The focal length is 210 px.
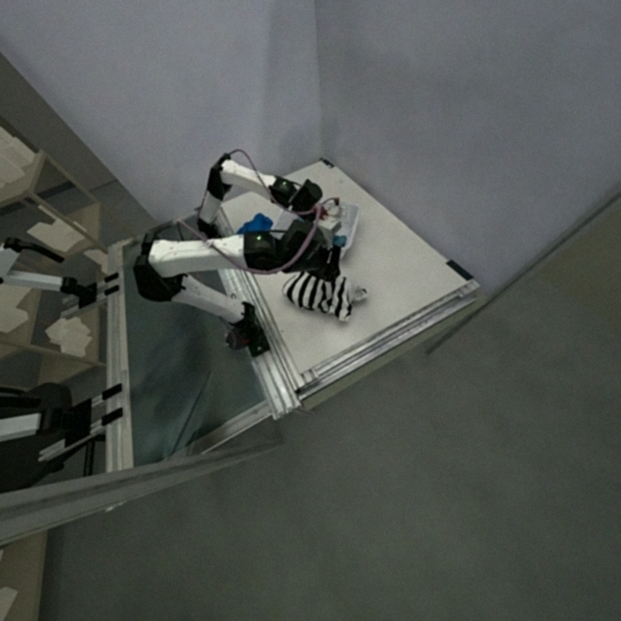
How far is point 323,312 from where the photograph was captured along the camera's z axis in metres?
0.770

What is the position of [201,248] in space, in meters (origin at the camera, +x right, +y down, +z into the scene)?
(-0.219, -0.125, 0.424)

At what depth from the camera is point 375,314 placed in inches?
29.86

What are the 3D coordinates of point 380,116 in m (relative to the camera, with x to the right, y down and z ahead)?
(0.282, -0.780, 0.846)

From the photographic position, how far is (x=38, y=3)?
62.8 centimetres

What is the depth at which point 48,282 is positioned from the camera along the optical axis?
87.8 cm

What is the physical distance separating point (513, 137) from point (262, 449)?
1314mm

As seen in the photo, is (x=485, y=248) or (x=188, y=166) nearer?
(x=485, y=248)

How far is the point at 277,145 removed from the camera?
119.4cm

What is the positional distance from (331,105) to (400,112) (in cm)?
51.1

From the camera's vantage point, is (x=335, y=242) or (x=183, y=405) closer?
(x=183, y=405)

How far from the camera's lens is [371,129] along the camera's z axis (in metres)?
0.919

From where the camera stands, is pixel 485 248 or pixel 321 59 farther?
pixel 321 59

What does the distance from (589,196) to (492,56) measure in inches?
15.35

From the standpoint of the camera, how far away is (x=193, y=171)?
1.104 m

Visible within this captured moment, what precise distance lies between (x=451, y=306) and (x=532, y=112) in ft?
1.742

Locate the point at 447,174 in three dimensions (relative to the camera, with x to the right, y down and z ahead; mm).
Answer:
(466, -463, 715)

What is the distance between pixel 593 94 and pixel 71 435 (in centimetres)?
158.7

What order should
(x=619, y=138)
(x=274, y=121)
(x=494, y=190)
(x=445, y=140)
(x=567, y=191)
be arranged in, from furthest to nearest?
(x=274, y=121)
(x=445, y=140)
(x=494, y=190)
(x=567, y=191)
(x=619, y=138)

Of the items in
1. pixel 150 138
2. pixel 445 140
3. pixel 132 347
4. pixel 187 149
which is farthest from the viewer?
pixel 187 149

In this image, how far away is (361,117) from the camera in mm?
940

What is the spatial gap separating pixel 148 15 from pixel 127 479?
1.376 meters

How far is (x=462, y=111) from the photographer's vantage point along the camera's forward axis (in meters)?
0.593
